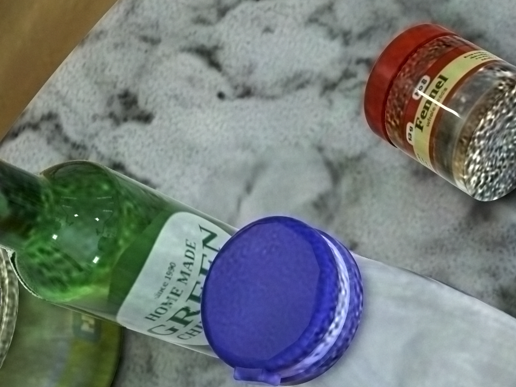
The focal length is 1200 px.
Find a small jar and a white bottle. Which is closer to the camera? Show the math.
Small jar: at (509, 115), depth ≈ 38.7 cm
White bottle: at (406, 380), depth ≈ 29.7 cm
Comparison: 29.7 < 38.7
Answer: white bottle
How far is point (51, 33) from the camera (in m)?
1.785
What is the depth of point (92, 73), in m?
0.555
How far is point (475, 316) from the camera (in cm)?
30.8
